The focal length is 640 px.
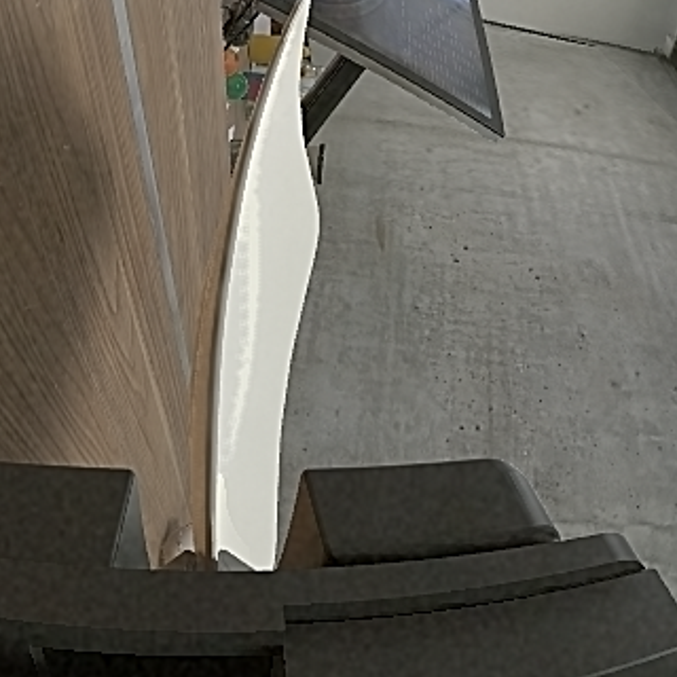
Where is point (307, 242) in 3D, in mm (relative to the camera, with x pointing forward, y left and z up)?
(340, 16, 51)

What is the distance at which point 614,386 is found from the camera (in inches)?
55.96

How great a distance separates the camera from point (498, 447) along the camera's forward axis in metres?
1.305

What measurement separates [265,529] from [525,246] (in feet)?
4.896

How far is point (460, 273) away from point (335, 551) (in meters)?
1.571

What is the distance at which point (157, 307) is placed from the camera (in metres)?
0.542

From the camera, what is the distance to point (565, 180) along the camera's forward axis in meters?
1.848

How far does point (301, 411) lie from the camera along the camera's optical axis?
4.289 feet

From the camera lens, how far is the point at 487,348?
1.451 m

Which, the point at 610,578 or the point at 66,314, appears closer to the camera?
the point at 610,578

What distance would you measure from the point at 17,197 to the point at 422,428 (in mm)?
1125

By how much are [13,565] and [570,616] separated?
0.123 feet

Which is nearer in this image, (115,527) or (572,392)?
(115,527)

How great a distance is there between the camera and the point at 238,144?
3.476 ft

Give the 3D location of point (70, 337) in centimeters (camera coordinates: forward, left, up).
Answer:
(35.8, 15.8, -0.2)

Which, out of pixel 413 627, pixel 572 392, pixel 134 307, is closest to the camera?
pixel 413 627

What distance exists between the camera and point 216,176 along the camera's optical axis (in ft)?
2.331
